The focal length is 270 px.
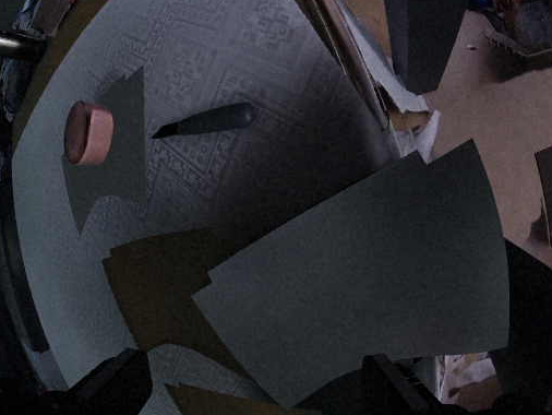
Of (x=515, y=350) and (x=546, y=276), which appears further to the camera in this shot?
(x=546, y=276)

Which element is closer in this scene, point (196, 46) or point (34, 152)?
point (196, 46)

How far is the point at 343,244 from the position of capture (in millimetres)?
190

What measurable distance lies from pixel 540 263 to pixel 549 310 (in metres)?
0.18

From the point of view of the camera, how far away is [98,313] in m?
0.39

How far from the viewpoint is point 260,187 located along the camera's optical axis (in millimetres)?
218

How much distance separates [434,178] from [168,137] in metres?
0.25

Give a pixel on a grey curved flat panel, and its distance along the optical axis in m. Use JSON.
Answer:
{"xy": [83, 185], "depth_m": 0.352}

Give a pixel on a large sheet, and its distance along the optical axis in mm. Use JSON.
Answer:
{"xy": [313, 146], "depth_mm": 195}

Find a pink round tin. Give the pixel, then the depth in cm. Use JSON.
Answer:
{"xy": [102, 123], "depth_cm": 28.1}

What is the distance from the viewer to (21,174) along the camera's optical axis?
60.6 cm

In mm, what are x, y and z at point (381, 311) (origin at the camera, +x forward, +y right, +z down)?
(182, 78, 79)

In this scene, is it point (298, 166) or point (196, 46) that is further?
point (196, 46)

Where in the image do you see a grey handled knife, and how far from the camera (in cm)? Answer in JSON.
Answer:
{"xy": [240, 120], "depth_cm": 19.9}

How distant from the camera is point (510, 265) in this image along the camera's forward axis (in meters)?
0.40

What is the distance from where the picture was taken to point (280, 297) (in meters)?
0.22

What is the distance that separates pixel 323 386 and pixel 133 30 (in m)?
0.48

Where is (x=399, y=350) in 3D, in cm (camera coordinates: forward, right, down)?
(17.7, 9.7, 11.3)

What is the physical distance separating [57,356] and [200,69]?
1110 mm

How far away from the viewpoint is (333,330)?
200 millimetres

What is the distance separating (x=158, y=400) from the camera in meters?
0.34
